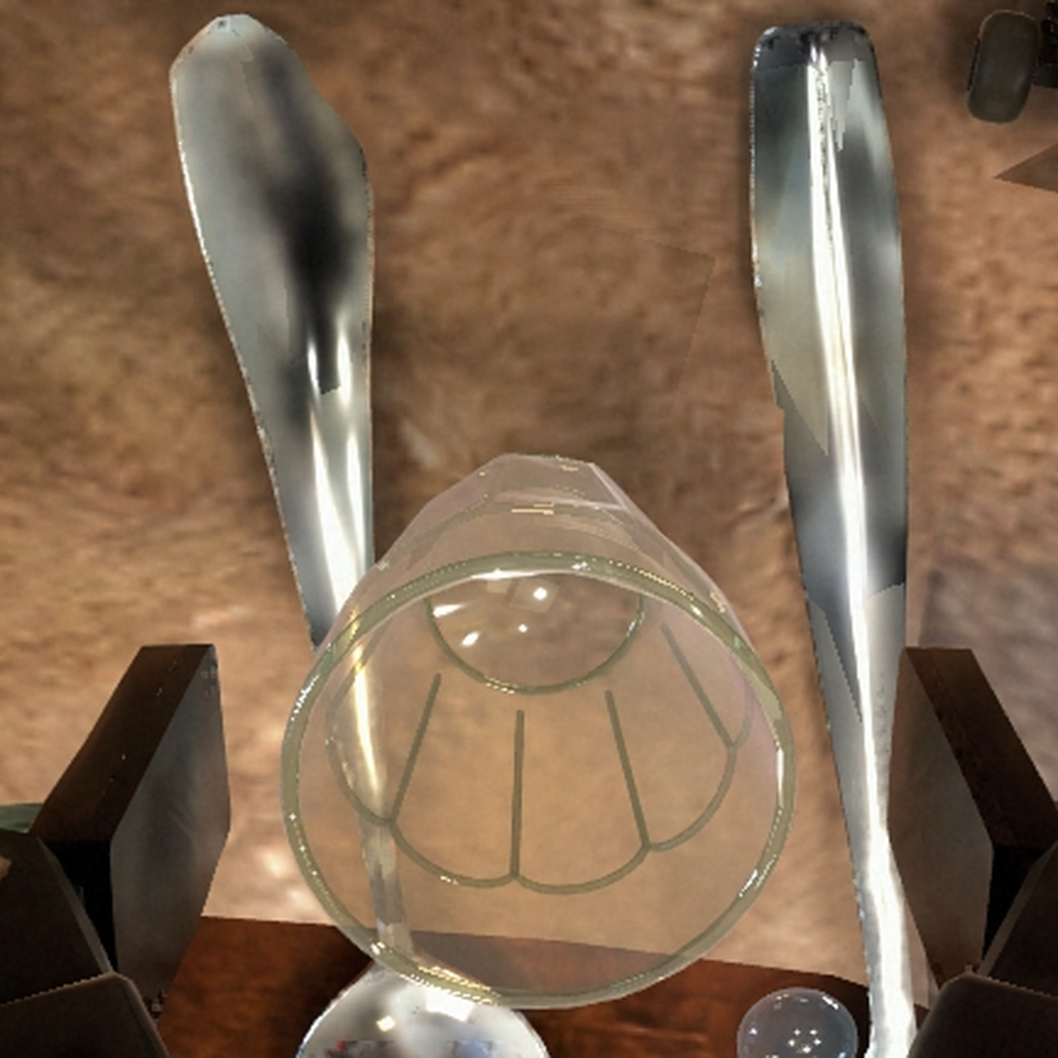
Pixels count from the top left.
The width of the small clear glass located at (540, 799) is 5.2 centimetres.
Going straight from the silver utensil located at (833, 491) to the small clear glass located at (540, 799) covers 5.6 centimetres.
